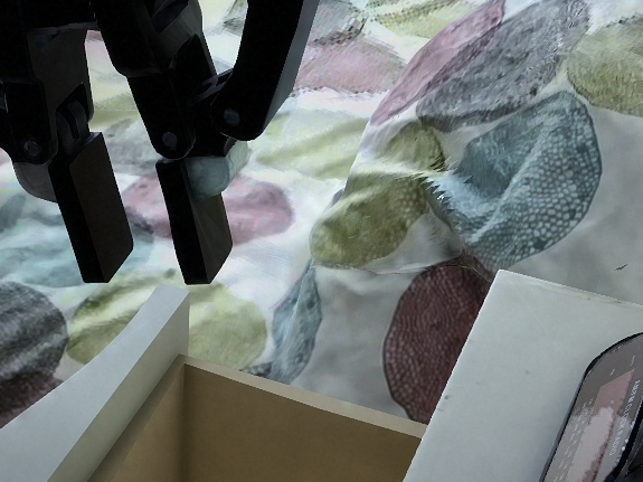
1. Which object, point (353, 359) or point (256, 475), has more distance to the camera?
Point (353, 359)
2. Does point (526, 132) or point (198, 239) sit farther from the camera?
Point (526, 132)
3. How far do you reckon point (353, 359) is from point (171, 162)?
52.9 centimetres
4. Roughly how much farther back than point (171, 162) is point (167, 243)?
70.4 centimetres
